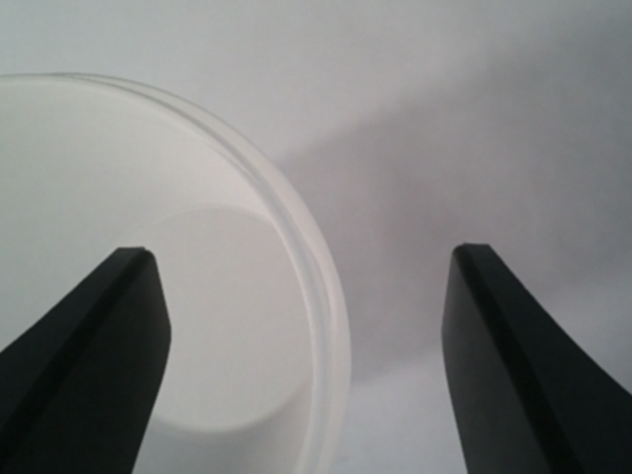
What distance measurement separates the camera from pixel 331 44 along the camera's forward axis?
0.243 metres

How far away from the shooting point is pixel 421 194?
0.780 ft

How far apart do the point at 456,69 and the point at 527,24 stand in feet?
0.112

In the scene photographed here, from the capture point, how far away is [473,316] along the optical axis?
0.086 m

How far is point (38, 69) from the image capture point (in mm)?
248

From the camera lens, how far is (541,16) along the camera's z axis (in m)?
0.240

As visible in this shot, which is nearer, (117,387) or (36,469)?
(36,469)

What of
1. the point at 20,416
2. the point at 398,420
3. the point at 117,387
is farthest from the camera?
the point at 398,420

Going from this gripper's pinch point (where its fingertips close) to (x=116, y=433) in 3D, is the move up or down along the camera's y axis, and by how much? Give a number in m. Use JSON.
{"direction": "down", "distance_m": 0.019}

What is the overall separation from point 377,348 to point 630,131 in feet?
0.434

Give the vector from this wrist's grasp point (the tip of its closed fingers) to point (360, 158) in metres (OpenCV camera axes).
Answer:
(0.019, -0.040, 0.134)

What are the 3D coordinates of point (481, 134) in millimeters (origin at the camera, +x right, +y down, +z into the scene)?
(66, -41, 238)

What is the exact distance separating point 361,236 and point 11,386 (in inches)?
6.95

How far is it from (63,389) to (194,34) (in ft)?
0.658

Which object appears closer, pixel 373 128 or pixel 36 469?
pixel 36 469

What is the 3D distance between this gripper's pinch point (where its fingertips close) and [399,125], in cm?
14.8

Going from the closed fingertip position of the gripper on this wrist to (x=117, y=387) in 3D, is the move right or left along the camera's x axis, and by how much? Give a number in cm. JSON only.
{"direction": "left", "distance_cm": 2.7}

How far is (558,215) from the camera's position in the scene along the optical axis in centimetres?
23.5

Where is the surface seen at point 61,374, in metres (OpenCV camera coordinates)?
(-0.030, 0.016, 0.073)

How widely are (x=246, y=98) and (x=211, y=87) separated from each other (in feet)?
0.049

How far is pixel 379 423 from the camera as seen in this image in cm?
23.3

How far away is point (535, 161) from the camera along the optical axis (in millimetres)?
237

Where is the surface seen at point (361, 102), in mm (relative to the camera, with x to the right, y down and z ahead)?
(18, -54, 241)

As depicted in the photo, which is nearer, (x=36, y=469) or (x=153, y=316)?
(x=36, y=469)

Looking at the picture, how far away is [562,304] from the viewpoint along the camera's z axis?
0.232 metres

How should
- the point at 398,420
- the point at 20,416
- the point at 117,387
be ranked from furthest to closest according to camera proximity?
1. the point at 398,420
2. the point at 117,387
3. the point at 20,416
